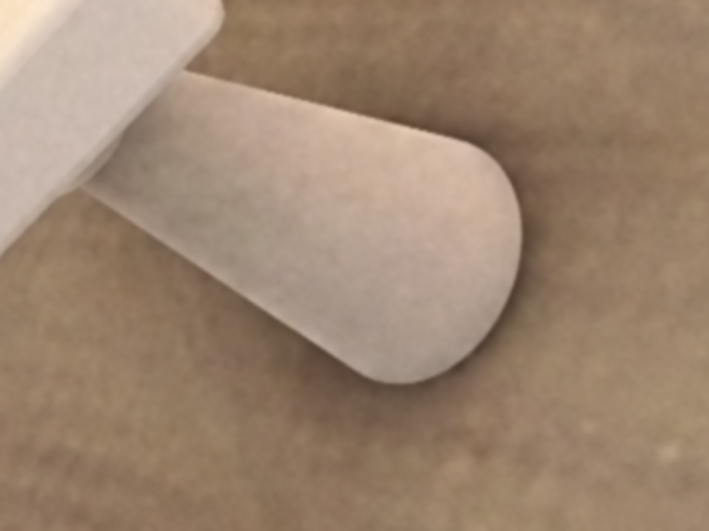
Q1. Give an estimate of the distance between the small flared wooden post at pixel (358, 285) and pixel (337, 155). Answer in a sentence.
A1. A string stretched from the small flared wooden post at pixel (358, 285) to pixel (337, 155) would measure 0.5 inches.

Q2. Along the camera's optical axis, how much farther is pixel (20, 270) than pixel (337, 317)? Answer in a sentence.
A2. The distance from the camera to pixel (20, 270) exceeds that to pixel (337, 317) by 2.3 inches.

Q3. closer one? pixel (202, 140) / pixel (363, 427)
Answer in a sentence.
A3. In the depth comparison of pixel (202, 140) and pixel (363, 427), the closer one is pixel (202, 140).

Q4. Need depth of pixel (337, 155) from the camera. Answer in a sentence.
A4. The photo places pixel (337, 155) at a depth of 5.6 inches.

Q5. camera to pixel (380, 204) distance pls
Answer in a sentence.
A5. Along the camera's viewing axis, pixel (380, 204) is 5.7 inches out.

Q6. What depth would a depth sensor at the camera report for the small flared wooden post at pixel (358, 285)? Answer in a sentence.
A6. The distance between the lens and the small flared wooden post at pixel (358, 285) is 5.7 inches.

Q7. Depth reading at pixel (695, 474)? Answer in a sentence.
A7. From the lens, pixel (695, 474) is about 5.4 inches away.

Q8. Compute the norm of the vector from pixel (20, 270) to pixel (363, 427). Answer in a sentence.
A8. Measured point to point, pixel (20, 270) and pixel (363, 427) are 2.5 inches apart.

